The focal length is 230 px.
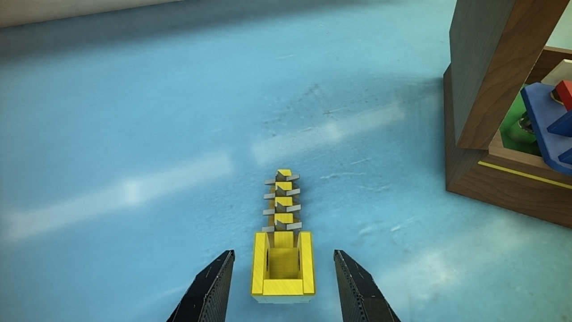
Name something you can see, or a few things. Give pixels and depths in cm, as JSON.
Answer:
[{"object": "yellow toothed block", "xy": [293, 263], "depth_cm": 10.3}]

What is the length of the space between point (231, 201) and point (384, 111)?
15.7cm

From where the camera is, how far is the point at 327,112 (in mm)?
208

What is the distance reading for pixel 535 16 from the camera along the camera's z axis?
0.078 metres

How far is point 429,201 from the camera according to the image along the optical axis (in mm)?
155

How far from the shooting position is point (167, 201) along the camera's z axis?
15.5 centimetres

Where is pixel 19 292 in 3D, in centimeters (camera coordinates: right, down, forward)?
(-14.5, 7.2, 12.3)

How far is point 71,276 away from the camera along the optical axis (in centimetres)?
12.7

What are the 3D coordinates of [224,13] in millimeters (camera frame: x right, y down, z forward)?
(-91, -219, 336)

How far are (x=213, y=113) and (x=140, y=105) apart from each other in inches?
2.85

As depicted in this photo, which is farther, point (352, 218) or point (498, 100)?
point (352, 218)

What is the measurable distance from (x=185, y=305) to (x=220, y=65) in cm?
24.5

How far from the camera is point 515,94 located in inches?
3.83

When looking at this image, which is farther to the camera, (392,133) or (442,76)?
(442,76)

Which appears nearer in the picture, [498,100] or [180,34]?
[498,100]

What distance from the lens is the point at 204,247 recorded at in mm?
137

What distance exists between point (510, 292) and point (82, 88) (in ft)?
1.229

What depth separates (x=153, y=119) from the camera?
203mm
